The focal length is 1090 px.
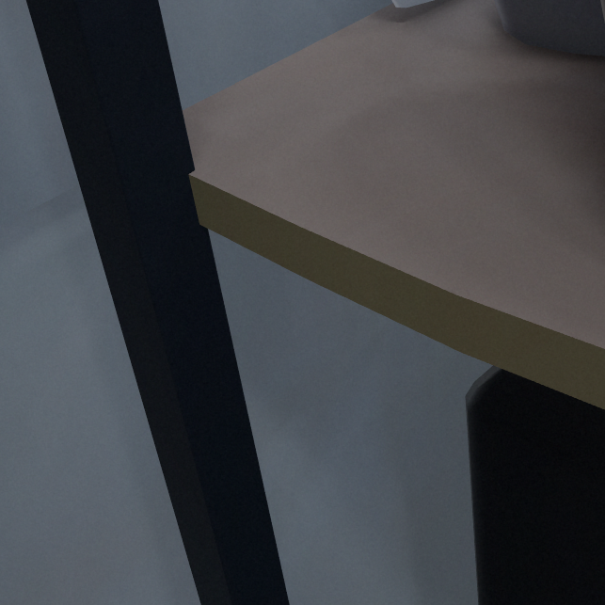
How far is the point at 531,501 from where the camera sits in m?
0.684

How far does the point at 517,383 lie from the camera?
672mm

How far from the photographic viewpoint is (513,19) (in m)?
0.507

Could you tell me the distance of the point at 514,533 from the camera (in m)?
0.716

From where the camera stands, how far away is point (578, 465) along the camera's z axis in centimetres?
63.7

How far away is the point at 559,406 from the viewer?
652 mm

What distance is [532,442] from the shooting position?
658mm

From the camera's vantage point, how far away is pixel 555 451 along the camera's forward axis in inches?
25.48
